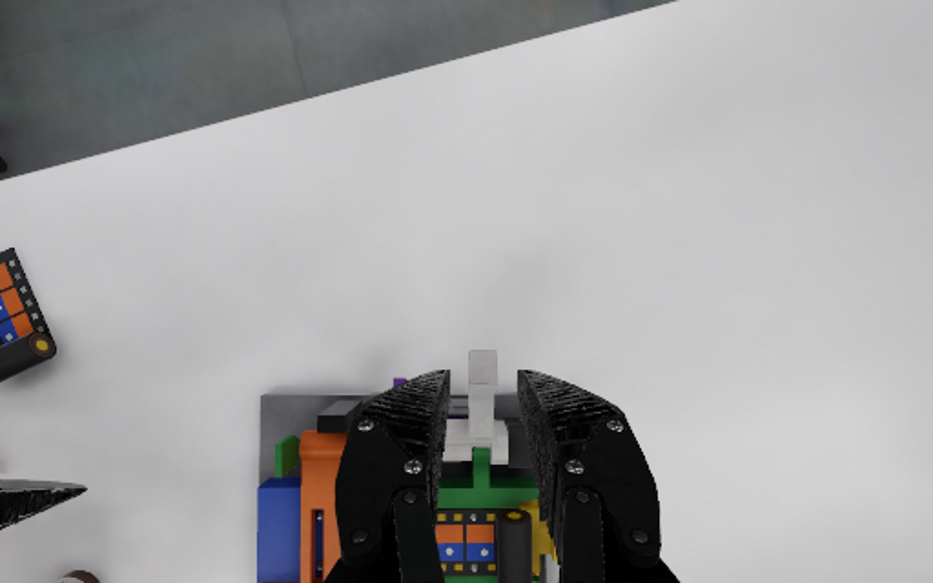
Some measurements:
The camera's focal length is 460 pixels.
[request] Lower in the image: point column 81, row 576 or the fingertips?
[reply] point column 81, row 576
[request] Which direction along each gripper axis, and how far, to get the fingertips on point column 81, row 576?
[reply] 31.2 cm left, 23.2 cm down, 10.3 cm forward
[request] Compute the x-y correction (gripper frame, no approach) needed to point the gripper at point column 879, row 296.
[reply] 33.0 cm right, 2.5 cm down
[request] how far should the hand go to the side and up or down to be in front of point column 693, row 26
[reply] 18.2 cm right, 18.6 cm up
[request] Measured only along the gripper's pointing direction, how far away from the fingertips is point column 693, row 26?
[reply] approximately 26.2 cm
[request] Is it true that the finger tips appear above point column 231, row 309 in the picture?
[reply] no
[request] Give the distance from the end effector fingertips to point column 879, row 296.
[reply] approximately 37.8 cm
